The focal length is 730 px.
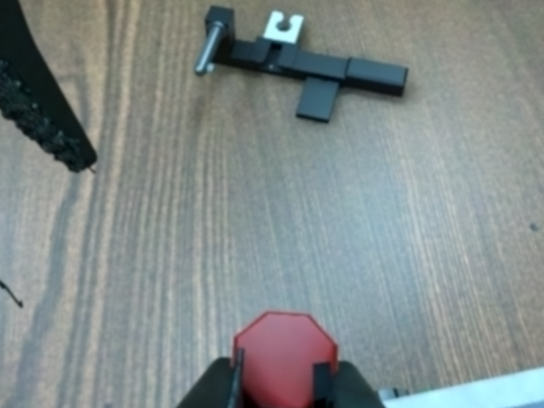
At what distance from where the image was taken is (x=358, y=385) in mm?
85

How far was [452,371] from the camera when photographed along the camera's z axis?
461mm

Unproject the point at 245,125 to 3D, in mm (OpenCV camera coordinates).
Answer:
(-20, -61, 561)

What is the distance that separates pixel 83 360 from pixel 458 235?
0.263 meters

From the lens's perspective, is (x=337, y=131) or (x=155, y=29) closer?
(x=337, y=131)

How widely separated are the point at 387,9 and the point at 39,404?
41.5 centimetres

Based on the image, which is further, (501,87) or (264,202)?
(501,87)

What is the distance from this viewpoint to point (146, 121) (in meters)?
0.563

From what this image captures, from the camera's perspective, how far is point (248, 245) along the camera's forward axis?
50.6 cm

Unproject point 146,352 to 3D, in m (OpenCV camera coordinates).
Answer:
(-0.080, 0.093, 0.467)

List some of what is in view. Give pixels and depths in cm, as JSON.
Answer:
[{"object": "push rod", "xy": [287, 335], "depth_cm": 9.1}, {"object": "black bar mechanism", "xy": [231, 51], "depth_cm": 58.0}]

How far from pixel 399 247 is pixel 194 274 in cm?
14.0

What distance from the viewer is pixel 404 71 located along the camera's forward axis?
22.22 inches

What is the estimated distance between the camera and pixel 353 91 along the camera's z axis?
0.578m

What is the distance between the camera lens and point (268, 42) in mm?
586

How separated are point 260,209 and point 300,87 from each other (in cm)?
11.7

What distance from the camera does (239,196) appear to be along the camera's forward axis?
0.527m

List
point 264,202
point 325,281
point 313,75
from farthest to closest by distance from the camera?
point 313,75, point 264,202, point 325,281
